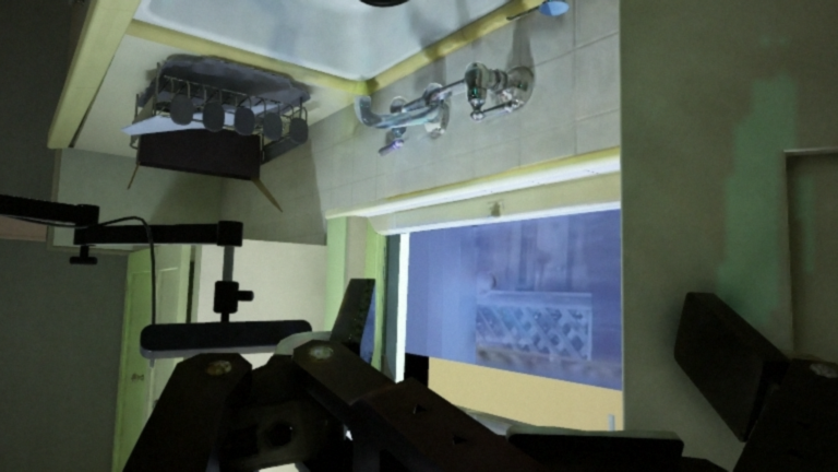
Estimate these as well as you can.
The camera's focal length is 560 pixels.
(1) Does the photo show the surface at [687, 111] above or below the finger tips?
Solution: above
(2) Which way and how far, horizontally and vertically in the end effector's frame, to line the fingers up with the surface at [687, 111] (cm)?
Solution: right: 5.1, up: 5.4
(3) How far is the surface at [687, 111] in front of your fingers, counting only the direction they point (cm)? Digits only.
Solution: 1.7
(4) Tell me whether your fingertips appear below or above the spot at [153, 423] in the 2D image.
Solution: above
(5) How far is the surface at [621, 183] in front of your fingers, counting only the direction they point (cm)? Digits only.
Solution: 1.6
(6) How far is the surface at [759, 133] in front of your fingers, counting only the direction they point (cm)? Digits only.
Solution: 0.6
